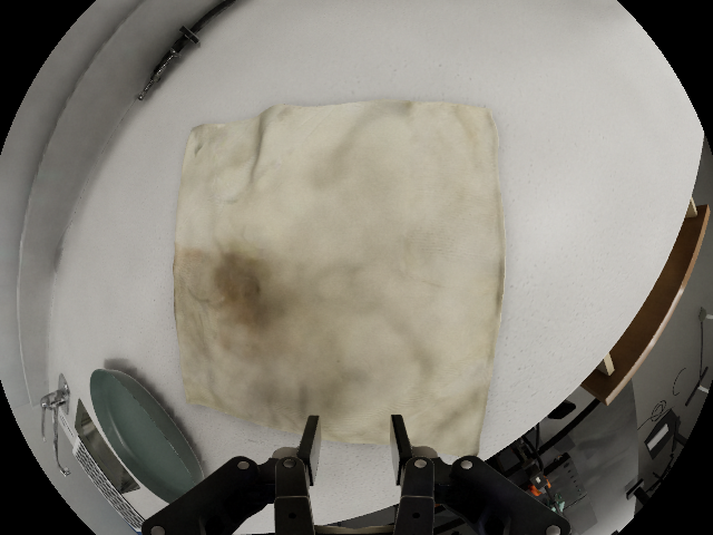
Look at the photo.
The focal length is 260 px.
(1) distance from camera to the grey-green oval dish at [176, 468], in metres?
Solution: About 0.226 m from the camera.
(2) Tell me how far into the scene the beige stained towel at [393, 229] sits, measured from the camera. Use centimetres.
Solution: 17.7 cm, roughly.
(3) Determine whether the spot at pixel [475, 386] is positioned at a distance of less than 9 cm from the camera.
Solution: No.
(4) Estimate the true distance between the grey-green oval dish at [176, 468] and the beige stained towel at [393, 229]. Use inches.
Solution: 17.0 in
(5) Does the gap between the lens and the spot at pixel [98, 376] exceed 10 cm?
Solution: Yes.
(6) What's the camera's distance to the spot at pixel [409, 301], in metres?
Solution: Its depth is about 0.176 m.
